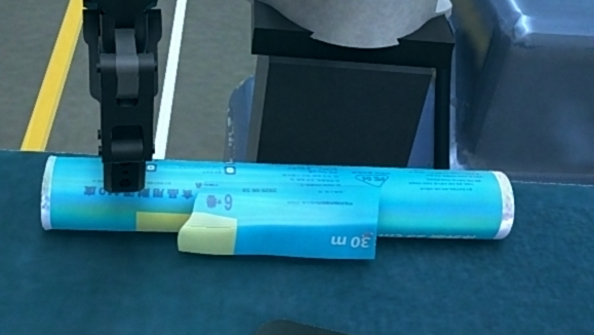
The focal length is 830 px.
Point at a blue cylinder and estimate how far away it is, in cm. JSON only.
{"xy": [287, 216], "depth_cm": 50.1}
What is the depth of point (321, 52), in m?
0.704
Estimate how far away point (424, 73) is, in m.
0.708
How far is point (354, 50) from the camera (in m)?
0.703
